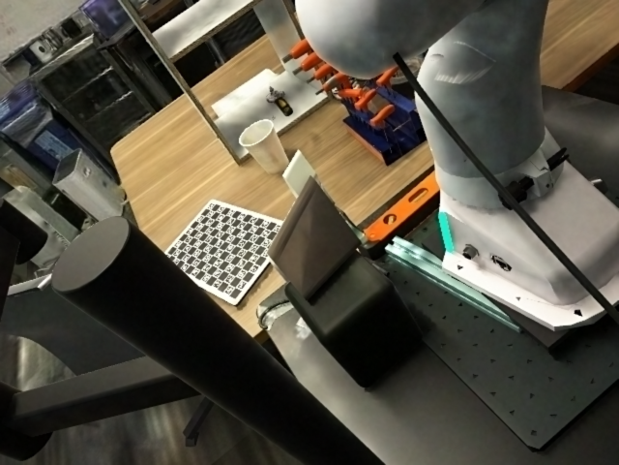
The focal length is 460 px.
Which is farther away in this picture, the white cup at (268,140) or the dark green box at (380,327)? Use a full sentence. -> Between the white cup at (268,140) and the dark green box at (380,327), the object deeper in the scene is the white cup.
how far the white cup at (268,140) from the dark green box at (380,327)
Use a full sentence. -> Taking depth into account, the white cup at (268,140) and the dark green box at (380,327) are 63.9 cm apart.
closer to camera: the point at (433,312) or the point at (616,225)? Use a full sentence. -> Comparing the point at (433,312) with the point at (616,225), the nearer to the camera is the point at (616,225).
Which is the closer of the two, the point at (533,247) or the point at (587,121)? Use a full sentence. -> In this photo, of the point at (533,247) and the point at (587,121), the one closer to the camera is the point at (533,247).
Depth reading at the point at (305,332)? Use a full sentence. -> The point at (305,332) has a depth from the camera of 64.2 cm.
